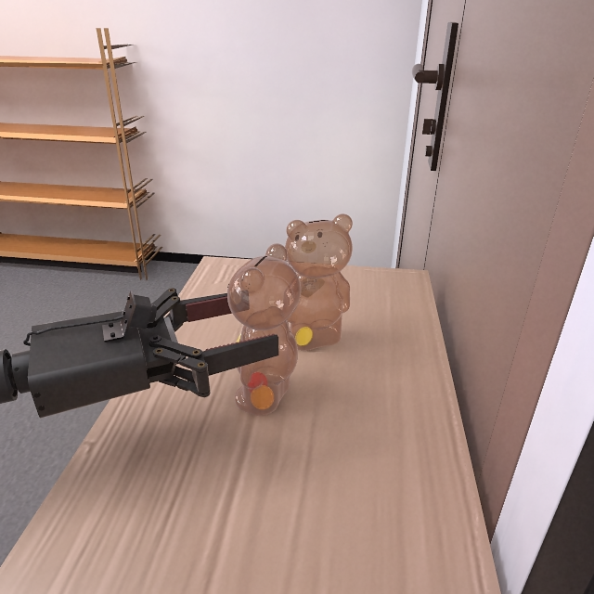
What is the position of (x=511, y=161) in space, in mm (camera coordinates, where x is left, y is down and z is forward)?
(-215, -135, 500)

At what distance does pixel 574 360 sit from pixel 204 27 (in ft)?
6.846

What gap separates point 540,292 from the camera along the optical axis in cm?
38.6

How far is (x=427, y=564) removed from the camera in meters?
0.408

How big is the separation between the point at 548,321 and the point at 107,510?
15.92 inches

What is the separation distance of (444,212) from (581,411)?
25.36 inches

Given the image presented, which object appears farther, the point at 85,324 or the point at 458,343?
the point at 458,343

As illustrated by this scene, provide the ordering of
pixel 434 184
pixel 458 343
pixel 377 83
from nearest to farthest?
pixel 458 343, pixel 434 184, pixel 377 83

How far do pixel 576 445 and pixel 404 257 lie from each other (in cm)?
137.5

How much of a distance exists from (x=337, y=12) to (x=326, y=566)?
198.7cm

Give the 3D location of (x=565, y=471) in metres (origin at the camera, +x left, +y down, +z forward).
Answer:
(-0.171, 0.111, 0.317)

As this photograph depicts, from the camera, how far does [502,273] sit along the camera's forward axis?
0.500m

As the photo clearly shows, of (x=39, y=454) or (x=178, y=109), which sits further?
(x=178, y=109)

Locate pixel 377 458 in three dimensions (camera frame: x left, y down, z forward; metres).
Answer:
(-0.081, 0.163, 0.503)

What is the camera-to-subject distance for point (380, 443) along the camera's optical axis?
521 mm

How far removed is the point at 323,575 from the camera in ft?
1.309

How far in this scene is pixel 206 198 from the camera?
235.8 centimetres

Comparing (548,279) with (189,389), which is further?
(189,389)

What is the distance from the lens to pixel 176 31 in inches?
79.26

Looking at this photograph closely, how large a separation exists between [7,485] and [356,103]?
71.24 inches

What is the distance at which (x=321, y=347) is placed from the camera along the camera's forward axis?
0.665 metres

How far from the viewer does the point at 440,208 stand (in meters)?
0.947

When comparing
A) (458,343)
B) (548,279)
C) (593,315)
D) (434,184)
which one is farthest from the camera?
(434,184)
